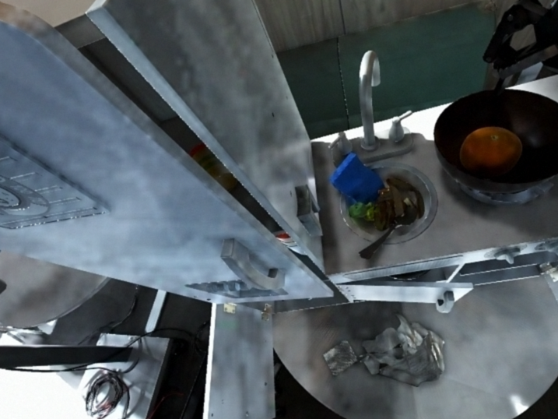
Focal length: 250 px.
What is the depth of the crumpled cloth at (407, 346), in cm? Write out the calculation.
Physical size ~ 16.0 cm
Endpoints: (390, 378), (420, 325)
Size in the image = sqrt((420 - 390)**2 + (378 - 325)**2) = 61 px
Distance from the camera = focal length * physical size / size in the image = 250 * 16.0 / 61 = 65.6 cm
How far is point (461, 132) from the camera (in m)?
0.424
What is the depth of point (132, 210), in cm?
17.5
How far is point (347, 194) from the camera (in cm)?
45.8
